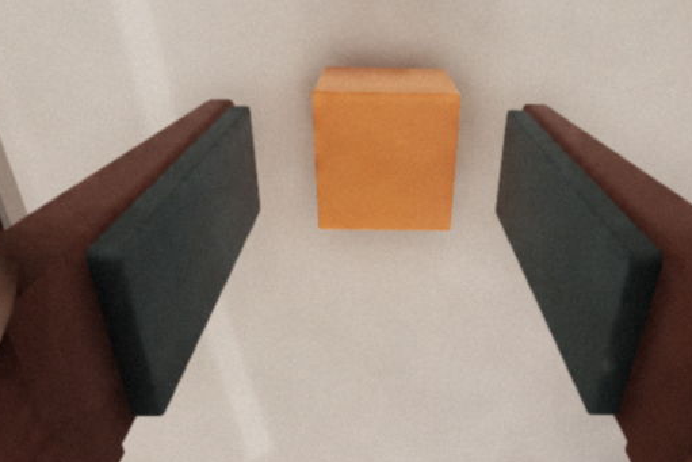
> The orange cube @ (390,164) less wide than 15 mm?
No.
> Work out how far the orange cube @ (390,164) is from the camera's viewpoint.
About 112 mm.
